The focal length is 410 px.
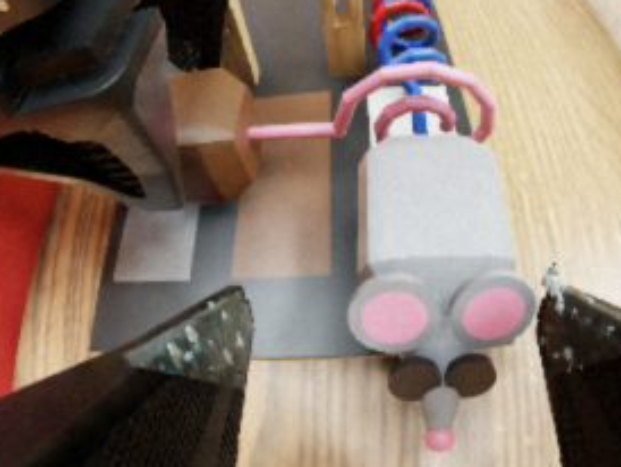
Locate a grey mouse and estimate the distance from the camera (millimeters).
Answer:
[429, 289], 85 millimeters

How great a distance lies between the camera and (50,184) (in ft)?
0.573

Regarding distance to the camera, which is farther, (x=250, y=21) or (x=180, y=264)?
(x=250, y=21)

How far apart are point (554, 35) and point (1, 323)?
306 millimetres

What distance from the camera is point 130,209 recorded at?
6.24 inches

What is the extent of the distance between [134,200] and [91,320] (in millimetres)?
62

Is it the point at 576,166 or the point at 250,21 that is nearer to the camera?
the point at 576,166

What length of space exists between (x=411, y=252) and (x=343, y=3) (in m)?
0.174

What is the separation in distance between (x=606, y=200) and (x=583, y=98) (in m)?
0.059

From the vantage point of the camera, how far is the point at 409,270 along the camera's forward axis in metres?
0.089

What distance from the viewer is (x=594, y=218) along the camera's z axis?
5.11 inches

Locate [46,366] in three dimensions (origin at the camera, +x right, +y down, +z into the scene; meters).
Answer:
(-0.110, 0.053, 0.139)

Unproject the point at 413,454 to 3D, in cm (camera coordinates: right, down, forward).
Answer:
(2.9, 6.7, 10.7)

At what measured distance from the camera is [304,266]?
0.443ft

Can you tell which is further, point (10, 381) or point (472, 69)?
point (472, 69)

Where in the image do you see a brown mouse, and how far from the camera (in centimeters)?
[214, 166], 12.6 centimeters

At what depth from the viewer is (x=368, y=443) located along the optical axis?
0.366 feet

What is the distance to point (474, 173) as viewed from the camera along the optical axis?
95mm

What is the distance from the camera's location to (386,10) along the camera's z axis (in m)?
0.146
